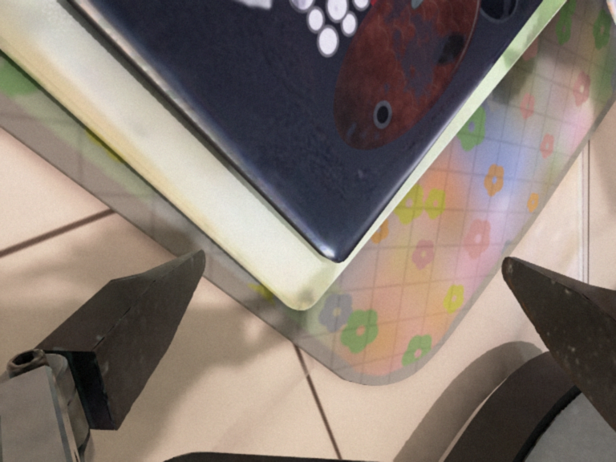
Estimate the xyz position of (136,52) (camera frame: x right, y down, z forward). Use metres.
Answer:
(-0.065, -0.068, 0.133)

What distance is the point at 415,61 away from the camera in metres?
0.201

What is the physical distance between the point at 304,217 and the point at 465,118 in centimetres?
15.6

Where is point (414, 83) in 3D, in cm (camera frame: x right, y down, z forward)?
(6.2, -8.6, 20.4)

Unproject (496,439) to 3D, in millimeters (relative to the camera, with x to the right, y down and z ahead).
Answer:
(154, 170, 288)

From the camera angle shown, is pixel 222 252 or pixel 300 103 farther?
pixel 222 252

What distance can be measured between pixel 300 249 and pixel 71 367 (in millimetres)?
150

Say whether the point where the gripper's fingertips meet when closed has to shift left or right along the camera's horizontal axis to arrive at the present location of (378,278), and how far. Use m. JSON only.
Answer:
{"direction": "right", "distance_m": 0.039}

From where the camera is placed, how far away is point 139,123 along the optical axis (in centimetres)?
15.4

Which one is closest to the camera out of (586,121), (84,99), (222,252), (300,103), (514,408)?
(84,99)

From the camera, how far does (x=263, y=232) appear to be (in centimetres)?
19.6

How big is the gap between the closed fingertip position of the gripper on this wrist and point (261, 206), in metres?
0.075

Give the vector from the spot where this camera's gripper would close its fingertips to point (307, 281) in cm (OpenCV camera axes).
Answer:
(-1.6, 2.6, 8.6)

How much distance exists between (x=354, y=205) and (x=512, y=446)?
0.242 metres

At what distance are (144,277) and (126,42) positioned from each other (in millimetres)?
95

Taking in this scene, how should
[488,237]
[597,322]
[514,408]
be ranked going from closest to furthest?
[597,322] < [514,408] < [488,237]

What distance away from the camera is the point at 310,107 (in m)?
0.175

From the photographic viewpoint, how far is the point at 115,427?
72 millimetres

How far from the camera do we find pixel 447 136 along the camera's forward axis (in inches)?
9.94

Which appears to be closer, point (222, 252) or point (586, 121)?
point (222, 252)

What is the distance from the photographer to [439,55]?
0.686 ft

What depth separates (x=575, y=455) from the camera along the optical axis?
0.849 ft

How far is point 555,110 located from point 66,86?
1.330 feet

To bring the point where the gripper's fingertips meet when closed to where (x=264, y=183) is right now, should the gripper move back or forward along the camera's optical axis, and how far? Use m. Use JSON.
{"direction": "forward", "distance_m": 0.039}

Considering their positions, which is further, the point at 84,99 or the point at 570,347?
the point at 84,99

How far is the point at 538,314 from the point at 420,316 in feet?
0.720

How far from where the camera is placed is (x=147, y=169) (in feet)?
0.524
